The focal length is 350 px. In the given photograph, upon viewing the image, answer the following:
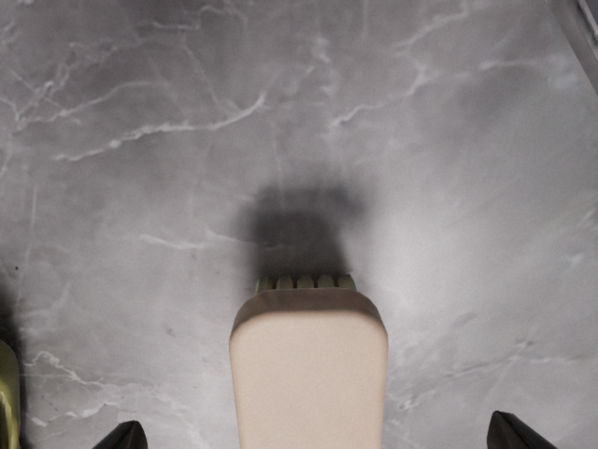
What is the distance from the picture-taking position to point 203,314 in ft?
0.53

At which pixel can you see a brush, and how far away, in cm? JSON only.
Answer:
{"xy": [320, 353], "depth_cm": 11.9}

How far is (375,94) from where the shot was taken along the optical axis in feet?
0.42

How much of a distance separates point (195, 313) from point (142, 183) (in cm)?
6.3

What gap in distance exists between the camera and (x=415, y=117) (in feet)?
0.43

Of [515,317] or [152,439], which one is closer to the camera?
[515,317]

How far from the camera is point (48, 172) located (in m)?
0.14

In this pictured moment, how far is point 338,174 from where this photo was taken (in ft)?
0.46

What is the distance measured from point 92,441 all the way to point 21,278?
100 mm

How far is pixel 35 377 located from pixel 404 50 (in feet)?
0.73

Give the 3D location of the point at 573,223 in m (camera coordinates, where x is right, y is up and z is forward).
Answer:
(0.116, 0.001, 0.147)

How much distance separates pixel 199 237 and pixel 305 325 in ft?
0.20

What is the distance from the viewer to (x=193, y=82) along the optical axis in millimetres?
127

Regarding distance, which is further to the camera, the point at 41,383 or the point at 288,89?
the point at 41,383

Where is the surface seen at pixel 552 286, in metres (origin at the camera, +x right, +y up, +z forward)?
(0.115, -0.028, 0.158)

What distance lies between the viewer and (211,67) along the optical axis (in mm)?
125

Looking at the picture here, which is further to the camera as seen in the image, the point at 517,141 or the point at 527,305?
the point at 527,305

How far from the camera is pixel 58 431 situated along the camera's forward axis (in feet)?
0.60
